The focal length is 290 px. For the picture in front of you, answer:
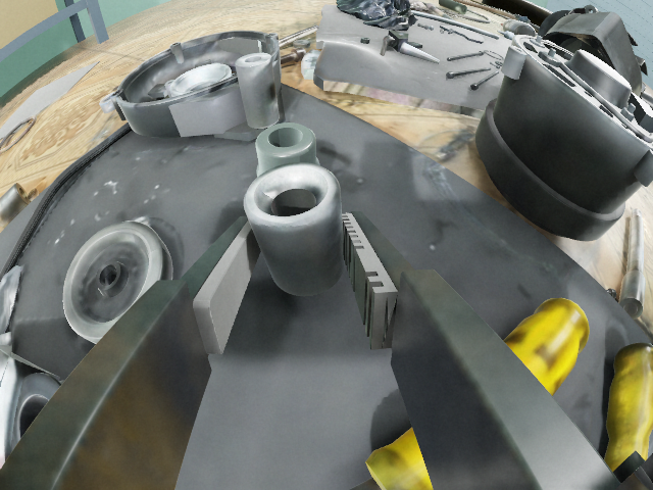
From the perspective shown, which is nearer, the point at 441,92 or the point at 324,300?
the point at 324,300

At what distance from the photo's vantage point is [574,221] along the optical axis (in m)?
0.12

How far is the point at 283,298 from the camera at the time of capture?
4.66 inches

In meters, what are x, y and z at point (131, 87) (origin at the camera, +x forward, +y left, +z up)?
(0.186, 0.168, 0.135)

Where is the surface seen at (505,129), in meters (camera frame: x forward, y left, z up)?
(0.141, -0.106, 0.069)

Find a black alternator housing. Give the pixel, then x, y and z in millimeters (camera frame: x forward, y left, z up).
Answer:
(566, 130), at (99, -116, 55)

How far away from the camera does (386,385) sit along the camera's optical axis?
0.326ft

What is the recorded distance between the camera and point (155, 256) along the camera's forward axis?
11.4 cm

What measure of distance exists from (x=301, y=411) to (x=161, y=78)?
29.3 centimetres

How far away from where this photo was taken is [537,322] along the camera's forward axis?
87 mm

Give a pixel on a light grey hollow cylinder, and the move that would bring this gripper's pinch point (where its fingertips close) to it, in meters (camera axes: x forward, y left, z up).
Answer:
(282, 219), offset (-0.027, 0.002, 0.002)

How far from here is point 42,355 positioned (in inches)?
3.63

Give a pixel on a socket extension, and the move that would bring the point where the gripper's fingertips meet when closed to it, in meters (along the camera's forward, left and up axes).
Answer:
(634,285), offset (0.016, -0.211, -0.031)

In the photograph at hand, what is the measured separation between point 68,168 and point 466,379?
0.25 metres

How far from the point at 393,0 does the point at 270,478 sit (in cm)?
60.9

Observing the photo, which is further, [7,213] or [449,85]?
[449,85]

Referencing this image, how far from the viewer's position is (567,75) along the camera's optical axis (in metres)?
0.10

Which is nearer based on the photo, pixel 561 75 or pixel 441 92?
pixel 561 75

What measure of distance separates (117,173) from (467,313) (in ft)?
0.71

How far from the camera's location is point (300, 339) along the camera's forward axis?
109 mm
